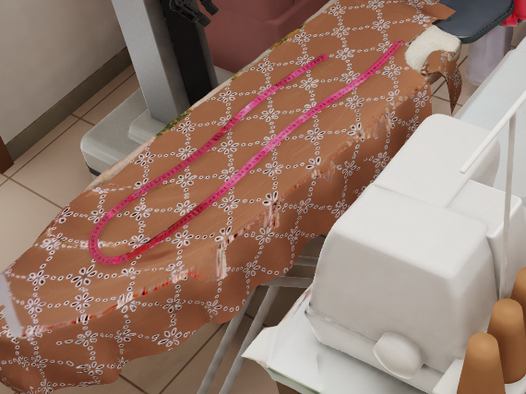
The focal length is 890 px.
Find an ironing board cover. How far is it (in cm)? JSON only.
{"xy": [101, 176], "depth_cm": 169.9}
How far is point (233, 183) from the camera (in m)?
1.60
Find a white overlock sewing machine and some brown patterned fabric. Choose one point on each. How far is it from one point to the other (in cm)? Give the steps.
White overlock sewing machine: at (454, 306), depth ≈ 97.5 cm
Brown patterned fabric: at (99, 338), depth ≈ 151.6 cm
Difference in the image plane ≈ 49.1 cm
Depth difference = 151.6 - 97.5 = 54.1 cm
Total distance = √(difference in the image plane² + depth difference²) = √(49.1² + 54.1²) = 73.1 cm
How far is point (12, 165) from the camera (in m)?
3.10
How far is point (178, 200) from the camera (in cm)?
160.6
